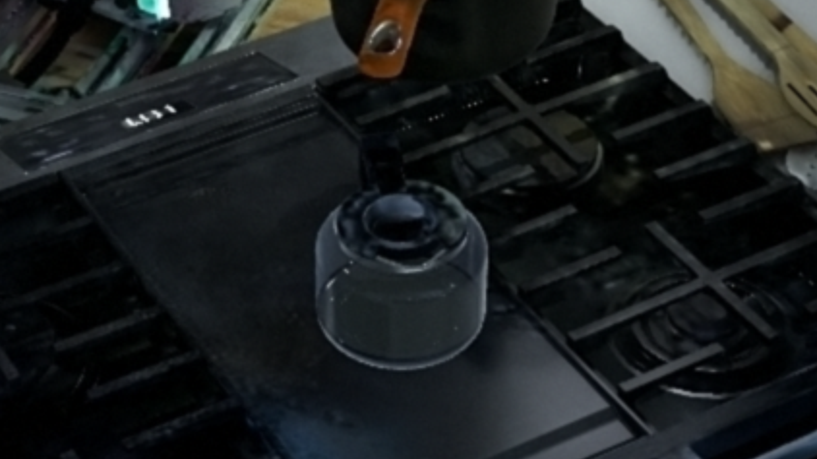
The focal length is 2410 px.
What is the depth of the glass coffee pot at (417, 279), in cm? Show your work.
Real span ~ 15.7 cm
Opposite edges: (401, 154), (401, 369)
Span in the image = 369 - 154 = 215 px
Distance from the camera = focal length * real span / span in the image = 2410 * 15.7 / 215 = 176.0 cm
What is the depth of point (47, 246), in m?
1.90
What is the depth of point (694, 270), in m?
1.77
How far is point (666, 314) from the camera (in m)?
1.79
